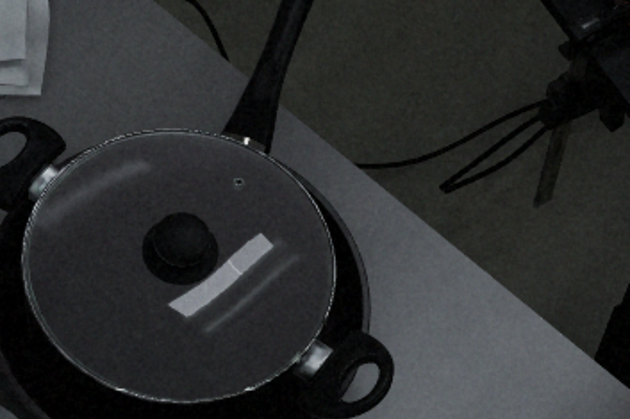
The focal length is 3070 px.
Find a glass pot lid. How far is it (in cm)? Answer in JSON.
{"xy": [218, 252], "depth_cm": 239.2}
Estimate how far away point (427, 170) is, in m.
3.677
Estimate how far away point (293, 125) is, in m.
2.611
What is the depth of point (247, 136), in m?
2.543
